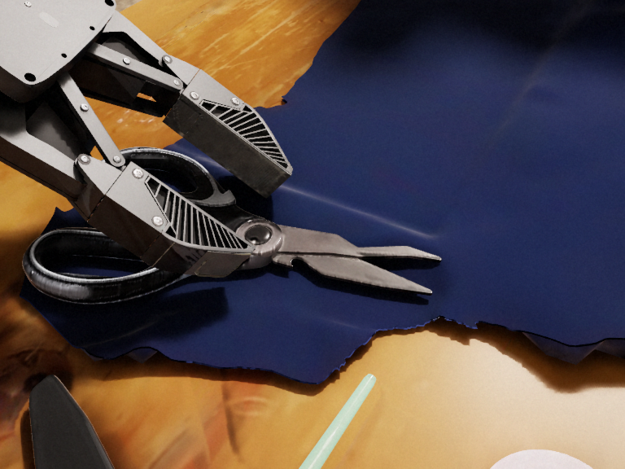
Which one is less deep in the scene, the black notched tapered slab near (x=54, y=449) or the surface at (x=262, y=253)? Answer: black notched tapered slab near (x=54, y=449)
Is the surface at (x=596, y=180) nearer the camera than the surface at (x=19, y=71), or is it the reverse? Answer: surface at (x=19, y=71)
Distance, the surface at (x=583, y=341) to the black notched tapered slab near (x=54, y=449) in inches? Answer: 8.9
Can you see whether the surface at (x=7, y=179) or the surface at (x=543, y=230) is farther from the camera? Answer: surface at (x=7, y=179)
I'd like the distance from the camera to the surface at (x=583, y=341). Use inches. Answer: 11.7
